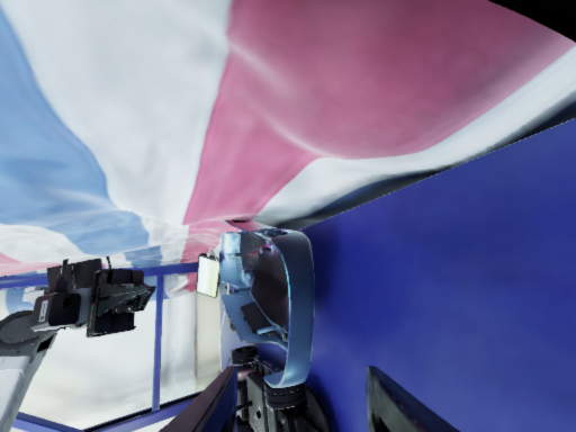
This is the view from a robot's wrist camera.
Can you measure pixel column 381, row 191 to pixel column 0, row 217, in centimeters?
30.3
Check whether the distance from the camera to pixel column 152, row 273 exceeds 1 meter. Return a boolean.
False
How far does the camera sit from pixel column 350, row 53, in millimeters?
47
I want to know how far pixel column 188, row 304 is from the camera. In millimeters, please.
757
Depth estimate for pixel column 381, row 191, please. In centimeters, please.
21.7
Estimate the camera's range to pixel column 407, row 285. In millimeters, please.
133
